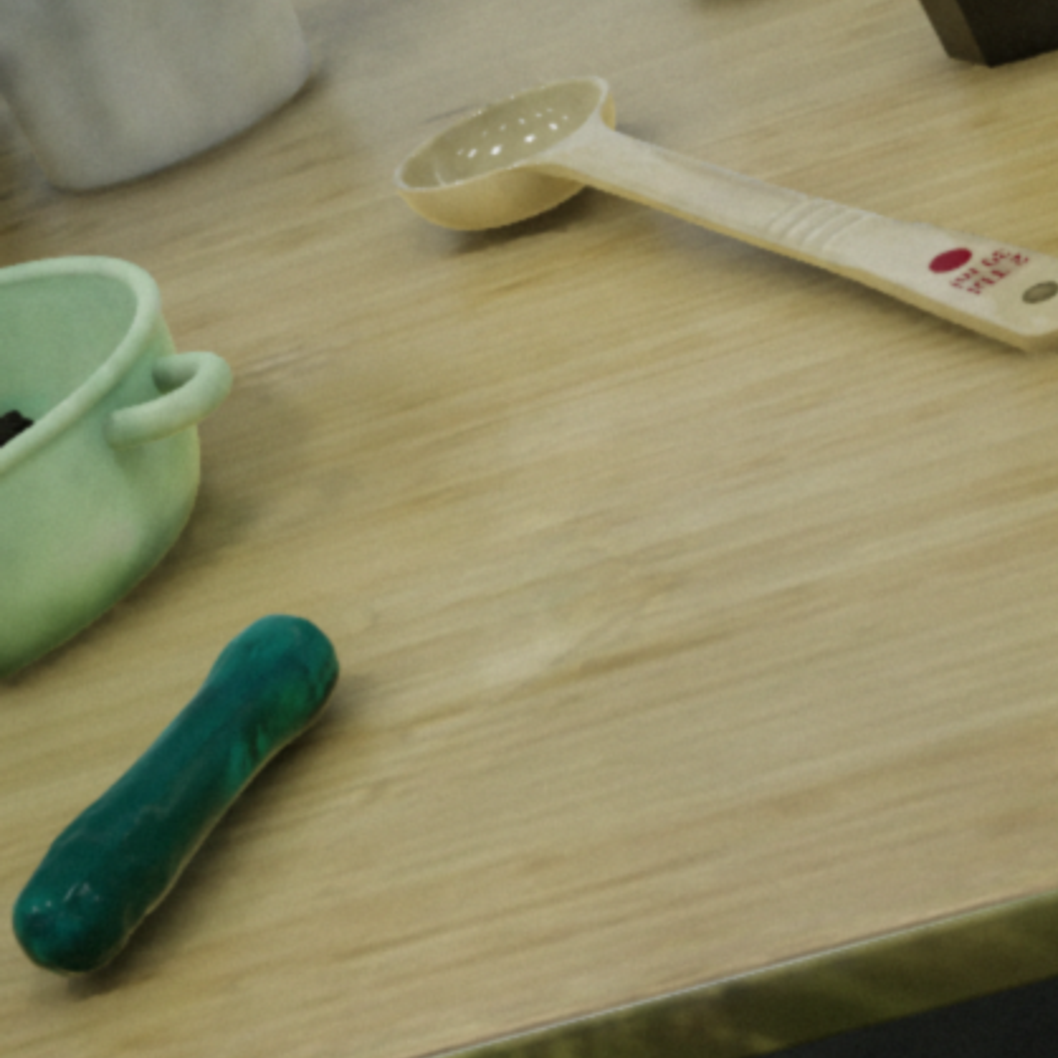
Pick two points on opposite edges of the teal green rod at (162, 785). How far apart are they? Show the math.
True size ~ 2.1 cm
Endpoints: (135, 762), (212, 827)
Apparent size = sqrt((212 - 135)**2 + (827 - 762)**2) = 101 px
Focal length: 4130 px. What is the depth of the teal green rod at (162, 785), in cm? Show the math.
Depth = focal length * true size / apparent size = 4130 * 2.1 / 101 = 85.9 cm
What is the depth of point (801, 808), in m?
0.797
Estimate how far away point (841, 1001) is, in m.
0.750
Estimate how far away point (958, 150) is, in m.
1.075
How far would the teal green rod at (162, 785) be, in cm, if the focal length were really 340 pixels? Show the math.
Depth = focal length * true size / apparent size = 340 * 2.1 / 101 = 7.1 cm
